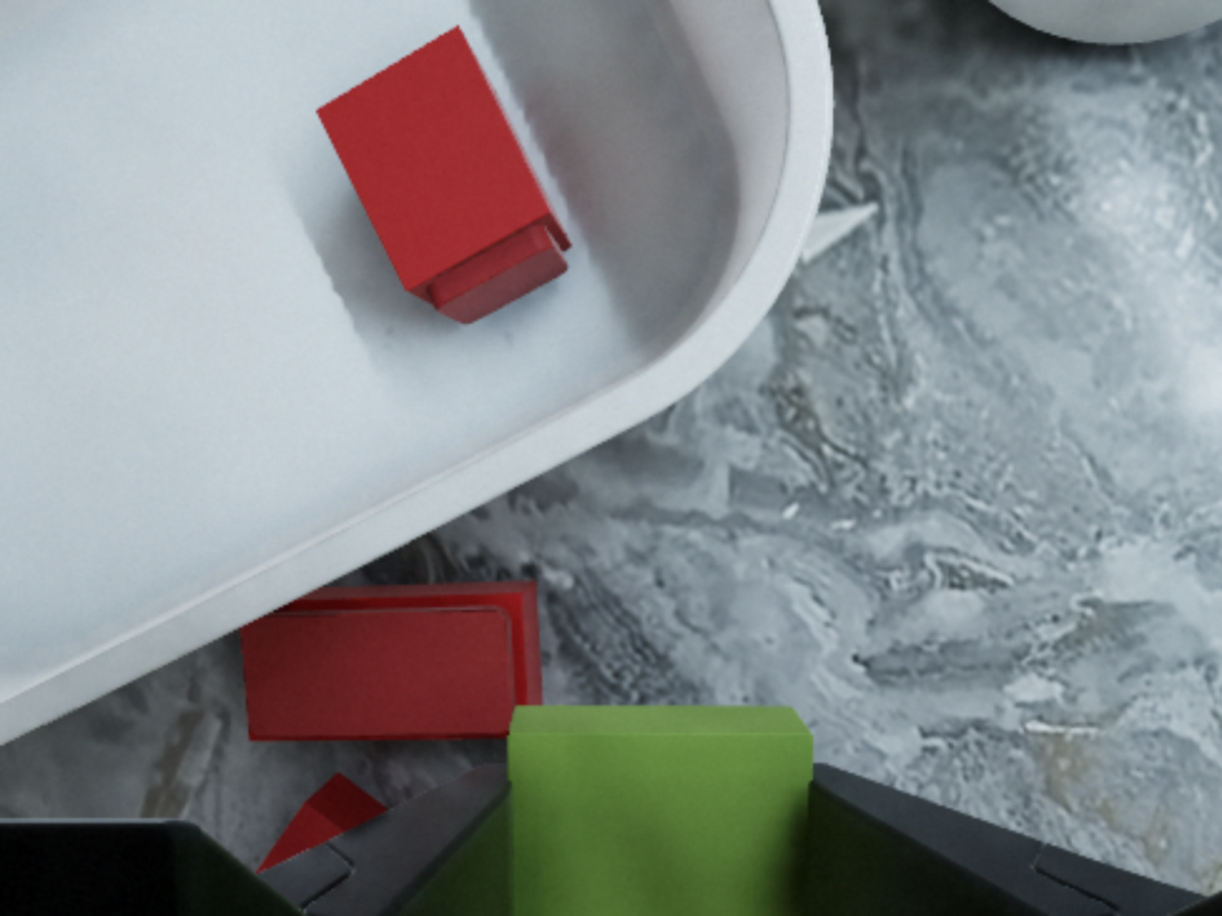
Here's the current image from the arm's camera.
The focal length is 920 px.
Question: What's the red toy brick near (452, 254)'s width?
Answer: 3.2 centimeters wide.

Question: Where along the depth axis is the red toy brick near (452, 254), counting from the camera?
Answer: 17.4 centimeters.

